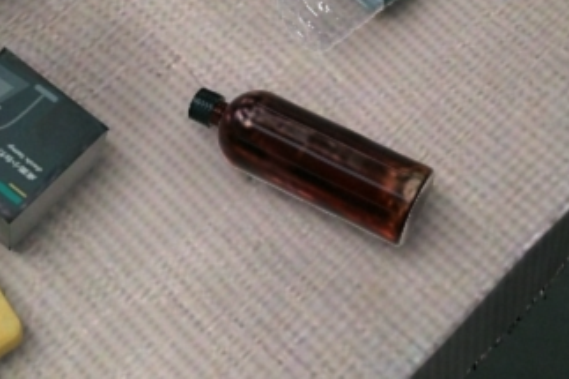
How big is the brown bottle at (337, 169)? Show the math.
True size ≈ 17.8 cm
Opposite edges: (213, 109), (422, 211)
Size in pixels = √((422 - 213)² + (211 - 109)²) = 233 px
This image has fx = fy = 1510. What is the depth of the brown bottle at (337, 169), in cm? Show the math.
Depth = focal length × true size / size in pixels = 1510 × 17.8 / 233 = 115.4 cm
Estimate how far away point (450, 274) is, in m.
1.146
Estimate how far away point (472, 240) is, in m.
1.159
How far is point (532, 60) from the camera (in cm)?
123.9
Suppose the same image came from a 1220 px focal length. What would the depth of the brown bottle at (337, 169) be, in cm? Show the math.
Depth = focal length × true size / size in pixels = 1220 × 17.8 / 233 = 93.2 cm
